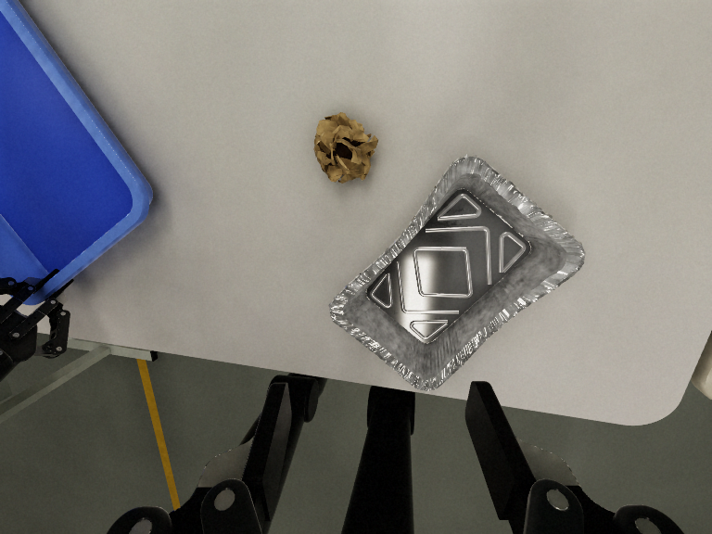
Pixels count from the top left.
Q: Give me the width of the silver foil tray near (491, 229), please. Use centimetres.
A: 13.9 centimetres
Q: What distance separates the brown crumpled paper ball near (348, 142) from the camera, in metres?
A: 0.314 metres
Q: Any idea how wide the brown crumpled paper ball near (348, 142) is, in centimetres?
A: 5.8 centimetres
